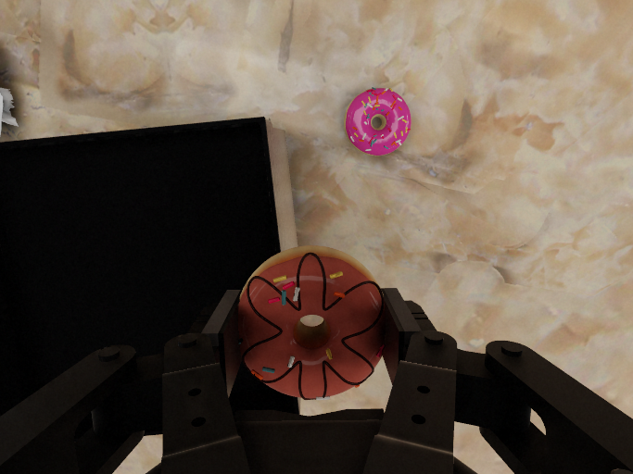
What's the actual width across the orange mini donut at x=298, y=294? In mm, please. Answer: 50
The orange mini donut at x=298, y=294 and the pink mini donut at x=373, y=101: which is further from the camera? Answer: pink mini donut
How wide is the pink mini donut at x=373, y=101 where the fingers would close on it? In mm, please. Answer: 54
